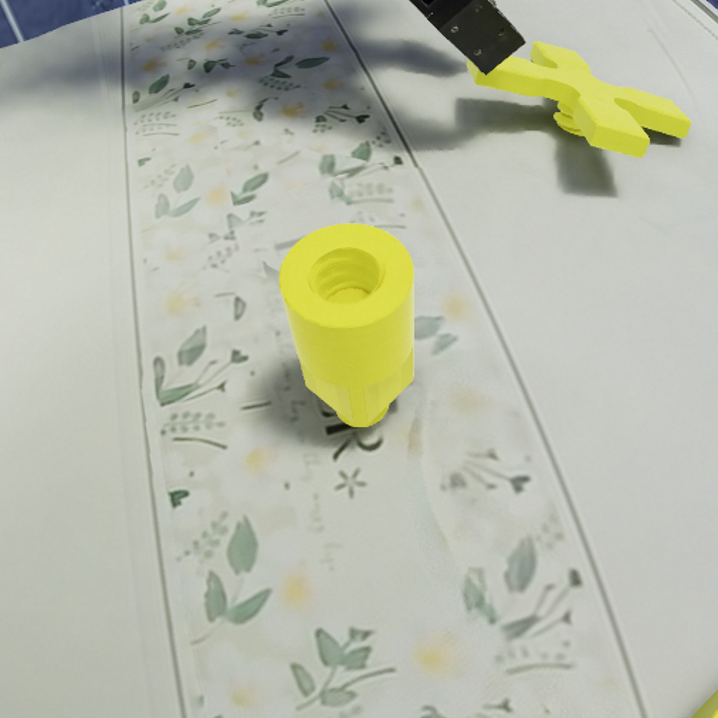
Estimate how far the spot at (x=434, y=13) lies from the spot at (x=500, y=27) in the physical scene. Use centimetres. Just the number.
3.3
I'd like to know which is nearer the camera: the spot at (x=500, y=27) or the yellow threaded column at (x=341, y=318).
yellow threaded column at (x=341, y=318)
Could you work out the distance between the spot at (x=586, y=104) and the yellow threaded column at (x=341, y=318)? Use centimetres. Just the number.
20.0
From the viewpoint of this shot, is the spot at (x=434, y=13) under 42 cm away? Yes or no?
Yes
What's the depth of the spot at (x=586, y=104) in this frame? Use centimetres. Just the number.
30.8
I'm checking: the spot at (x=346, y=244) further than 9.8 cm from the camera? Yes or no?
Yes
